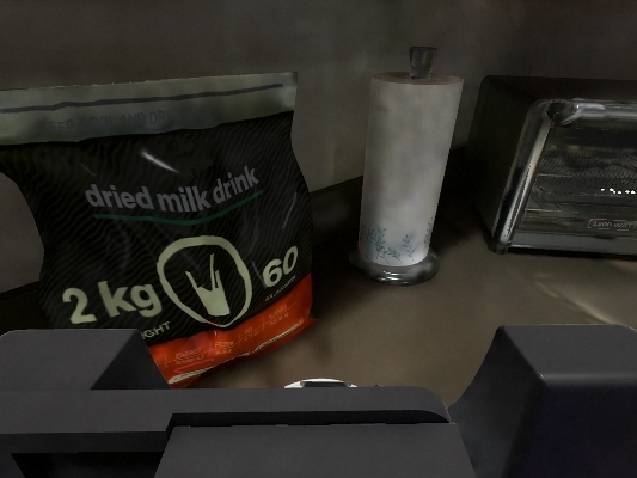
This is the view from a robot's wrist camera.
nearest to cam (the paper towel holder at pixel (427, 271)|the white paper towel roll at pixel (392, 175)): the white paper towel roll
point (165, 127)-point (340, 35) closer to camera: point (165, 127)
deeper of the toaster oven at pixel (636, 142) and point (6, 411): the toaster oven at pixel (636, 142)
